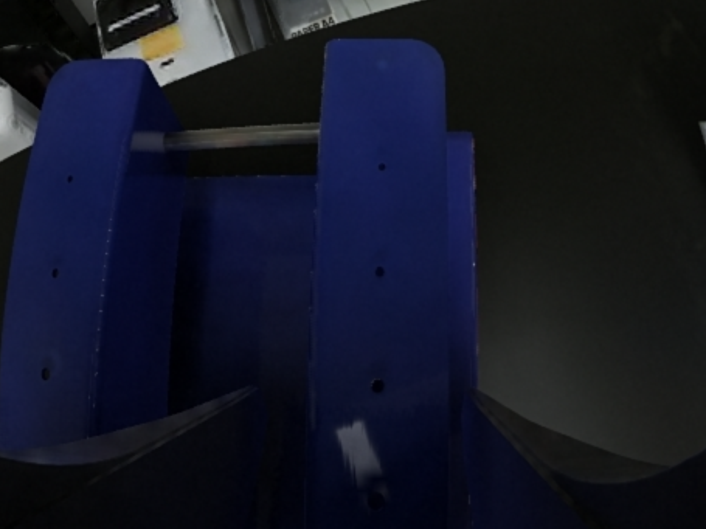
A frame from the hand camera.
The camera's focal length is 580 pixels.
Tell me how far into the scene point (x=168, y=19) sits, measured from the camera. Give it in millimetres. 913
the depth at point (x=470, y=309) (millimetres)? 150
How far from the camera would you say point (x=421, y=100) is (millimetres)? 117
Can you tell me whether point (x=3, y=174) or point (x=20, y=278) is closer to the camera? point (x=20, y=278)
